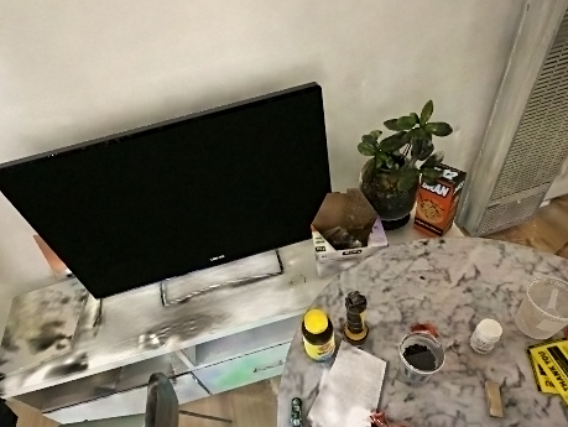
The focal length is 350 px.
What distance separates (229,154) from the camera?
3.461ft

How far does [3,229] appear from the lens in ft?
4.173

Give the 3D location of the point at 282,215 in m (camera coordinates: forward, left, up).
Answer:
(1.250, 0.005, -0.010)

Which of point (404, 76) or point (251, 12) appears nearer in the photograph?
point (251, 12)

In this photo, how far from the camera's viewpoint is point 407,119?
3.399ft

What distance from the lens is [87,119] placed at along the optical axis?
43.20 inches

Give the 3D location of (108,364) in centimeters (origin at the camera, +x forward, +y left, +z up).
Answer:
(115.8, 59.5, -51.1)

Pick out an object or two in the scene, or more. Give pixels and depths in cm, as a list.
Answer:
- translucent plastic tub [541, 291]: 89.3 cm
- potted plant [381, 172]: 120.1 cm
- television [87, 215]: 107.1 cm
- white paper [332, 410]: 83.5 cm
- yellow packet [563, 358]: 84.5 cm

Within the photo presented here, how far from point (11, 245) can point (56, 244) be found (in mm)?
389

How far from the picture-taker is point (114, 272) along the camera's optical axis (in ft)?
4.042

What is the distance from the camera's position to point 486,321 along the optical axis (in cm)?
84.5

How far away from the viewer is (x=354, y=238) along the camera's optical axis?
1242 millimetres

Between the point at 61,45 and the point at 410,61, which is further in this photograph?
the point at 410,61

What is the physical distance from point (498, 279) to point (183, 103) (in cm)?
111.4

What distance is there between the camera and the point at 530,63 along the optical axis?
1294 millimetres

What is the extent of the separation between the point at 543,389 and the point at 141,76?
4.431ft

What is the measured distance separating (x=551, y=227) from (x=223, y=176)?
1.961 m
